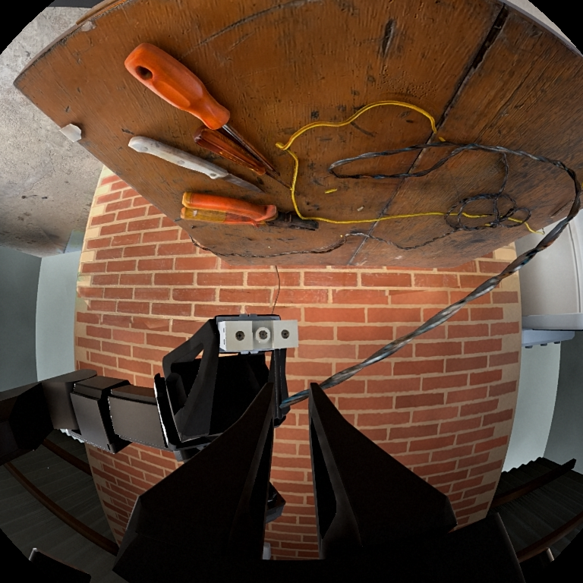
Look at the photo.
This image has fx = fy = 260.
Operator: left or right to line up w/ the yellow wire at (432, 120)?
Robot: right
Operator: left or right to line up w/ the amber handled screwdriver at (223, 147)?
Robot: left
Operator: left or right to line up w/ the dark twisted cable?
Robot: right
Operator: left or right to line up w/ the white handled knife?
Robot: left
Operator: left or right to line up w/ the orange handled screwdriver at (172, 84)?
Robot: left
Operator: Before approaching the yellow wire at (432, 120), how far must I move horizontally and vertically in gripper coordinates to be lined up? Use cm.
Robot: 11.7 right, 15.1 up
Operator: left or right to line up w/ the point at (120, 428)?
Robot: left
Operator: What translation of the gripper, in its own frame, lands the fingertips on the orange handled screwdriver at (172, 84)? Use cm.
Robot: 7.5 left, 15.8 up, 7.6 forward
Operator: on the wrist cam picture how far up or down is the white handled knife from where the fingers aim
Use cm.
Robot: 12.0 up
